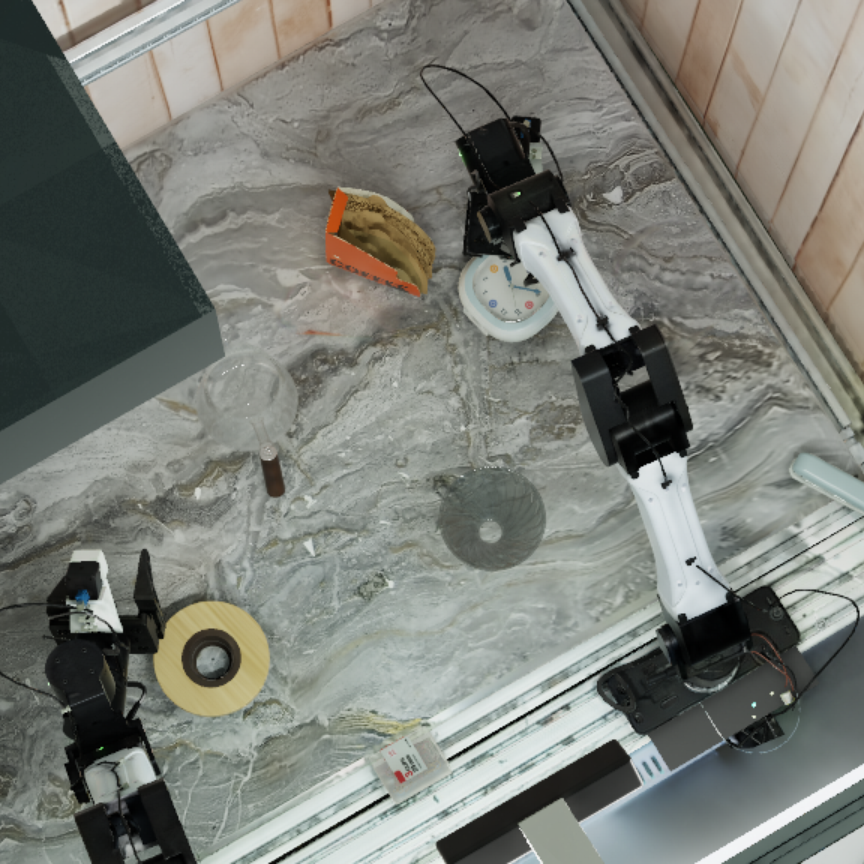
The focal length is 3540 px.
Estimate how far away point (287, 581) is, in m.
3.710
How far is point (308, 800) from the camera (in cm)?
367.2
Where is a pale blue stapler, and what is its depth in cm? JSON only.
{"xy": [818, 473], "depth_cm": 367.8}
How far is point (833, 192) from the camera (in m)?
3.578
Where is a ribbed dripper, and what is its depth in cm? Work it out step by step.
Position in the image: (492, 500)
Edges: (438, 519), (545, 519)
Size in the image = 545 - 438 = 107 px
True size ≈ 11.0 cm
Depth = focal length · true size / size in the image = 3540 · 11.0 / 107 = 363.9 cm
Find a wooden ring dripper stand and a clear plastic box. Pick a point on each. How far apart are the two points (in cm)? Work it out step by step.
Wooden ring dripper stand: at (243, 675), depth ≈ 366.2 cm
Clear plastic box: at (413, 755), depth ≈ 365.4 cm
Gap in the image plane ≈ 19.3 cm
Depth gap = 366.2 - 365.4 = 0.8 cm
Distance = √(gap in the image plane² + depth gap²) = √(19.3² + 0.8²) = 19.3 cm
